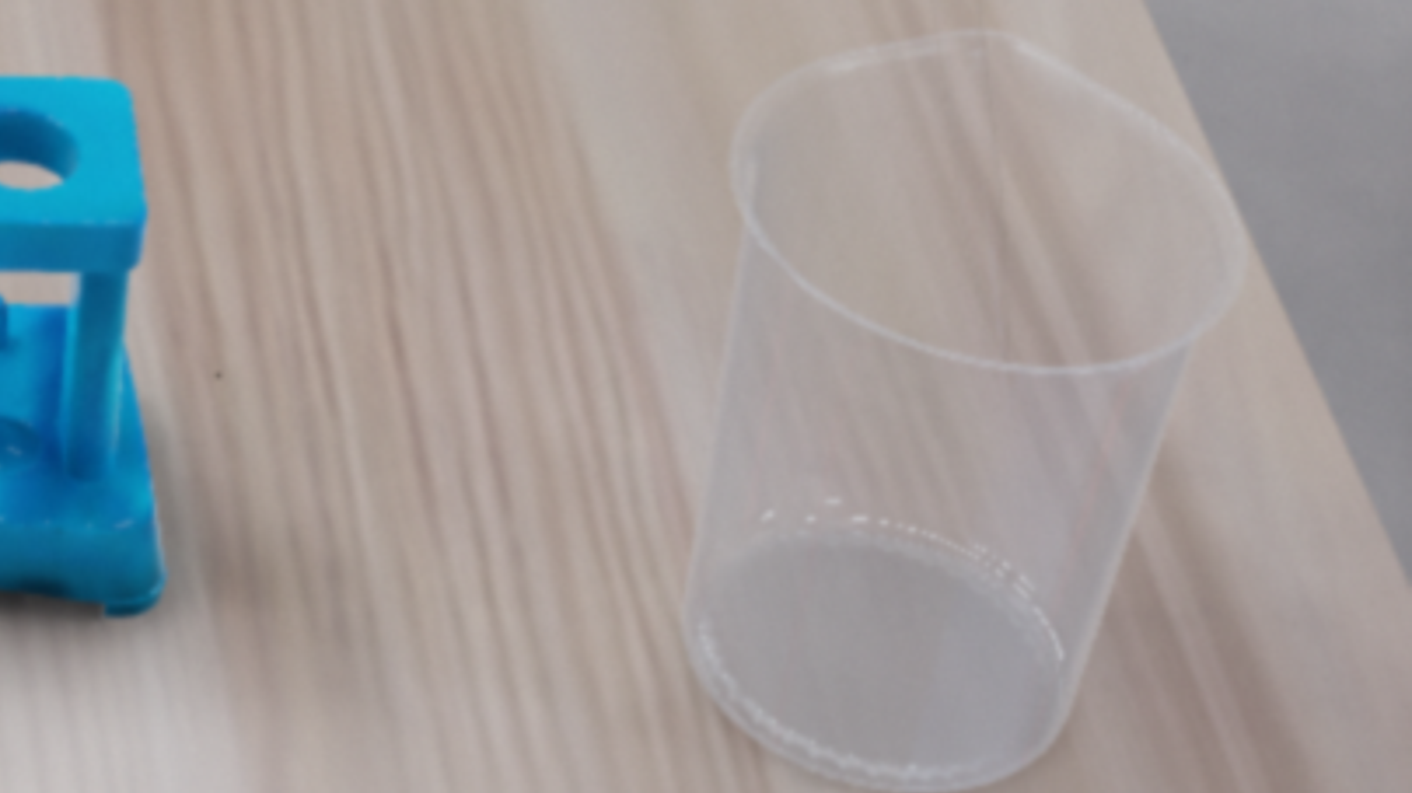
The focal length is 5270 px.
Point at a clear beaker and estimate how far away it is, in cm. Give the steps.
Location: (973, 487)
Endpoints: (769, 749), (1051, 52)
Apparent size = √((1051 − 769)² + (749 − 52)²) = 752 px
Real size ≈ 11.4 cm
Depth = focal length × real size ÷ apparent size = 5270 × 11.4 ÷ 752 = 79.9 cm
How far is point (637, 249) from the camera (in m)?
0.904
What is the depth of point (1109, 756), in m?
0.816
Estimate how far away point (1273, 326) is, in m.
0.907
